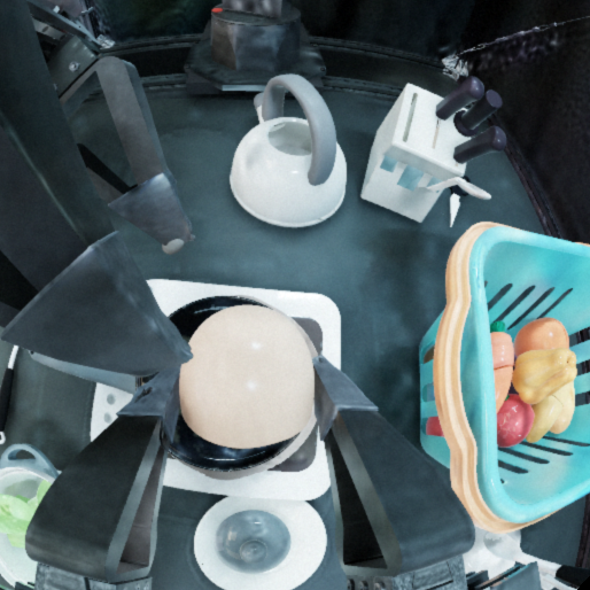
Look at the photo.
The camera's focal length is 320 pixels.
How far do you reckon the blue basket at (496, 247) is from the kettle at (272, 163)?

19.0cm.

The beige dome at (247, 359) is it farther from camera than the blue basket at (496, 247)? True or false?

False.

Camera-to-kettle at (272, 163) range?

25.9cm.

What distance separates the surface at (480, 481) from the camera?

12.7cm.

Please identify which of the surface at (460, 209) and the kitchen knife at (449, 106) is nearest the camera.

The kitchen knife at (449, 106).

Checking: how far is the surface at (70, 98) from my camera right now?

7.8cm.

